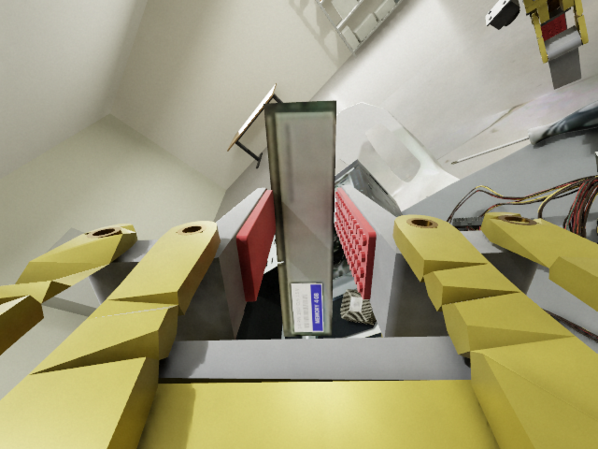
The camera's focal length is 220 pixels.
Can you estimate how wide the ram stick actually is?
30 mm
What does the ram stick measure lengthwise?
131 mm
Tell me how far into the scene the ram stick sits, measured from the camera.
109 mm
